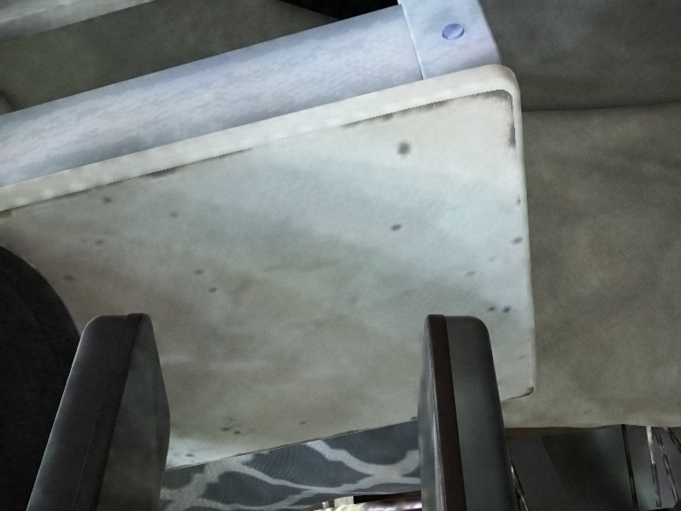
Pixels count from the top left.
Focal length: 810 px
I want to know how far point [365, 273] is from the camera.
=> 384 millimetres.
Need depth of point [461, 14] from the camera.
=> 327 millimetres.
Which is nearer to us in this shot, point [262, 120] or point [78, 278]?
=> Point [262, 120].
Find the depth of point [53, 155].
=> 339 millimetres.
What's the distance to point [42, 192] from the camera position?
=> 317 millimetres.
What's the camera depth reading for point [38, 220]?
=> 327 millimetres.
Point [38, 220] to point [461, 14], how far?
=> 189 millimetres.
